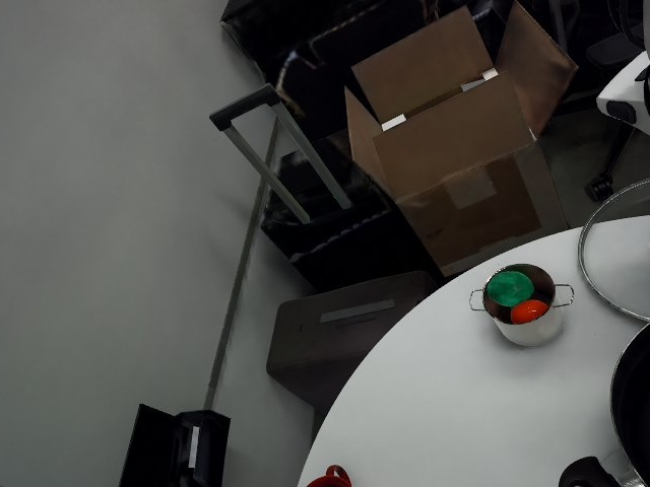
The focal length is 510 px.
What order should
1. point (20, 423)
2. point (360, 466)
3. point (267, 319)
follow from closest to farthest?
1. point (360, 466)
2. point (20, 423)
3. point (267, 319)

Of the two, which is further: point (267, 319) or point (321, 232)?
point (267, 319)

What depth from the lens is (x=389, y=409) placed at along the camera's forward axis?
74.1 centimetres

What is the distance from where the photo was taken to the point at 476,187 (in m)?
0.930

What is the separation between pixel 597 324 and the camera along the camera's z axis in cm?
66.4

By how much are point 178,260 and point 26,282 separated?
0.377m

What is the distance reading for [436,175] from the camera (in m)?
0.915

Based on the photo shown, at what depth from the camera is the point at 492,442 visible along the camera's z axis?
0.641 m

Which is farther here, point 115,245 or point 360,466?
point 115,245

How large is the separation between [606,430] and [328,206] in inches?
34.45

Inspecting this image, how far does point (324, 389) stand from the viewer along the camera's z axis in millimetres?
1438

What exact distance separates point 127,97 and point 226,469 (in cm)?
90.6

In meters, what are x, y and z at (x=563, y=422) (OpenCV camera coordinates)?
(0.283, 0.213, 0.614)

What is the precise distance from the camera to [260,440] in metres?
1.311

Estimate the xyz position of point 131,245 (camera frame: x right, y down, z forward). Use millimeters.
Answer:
(-419, 3, 1098)

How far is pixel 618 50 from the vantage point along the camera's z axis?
3.976 feet

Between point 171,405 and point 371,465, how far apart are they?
539 millimetres
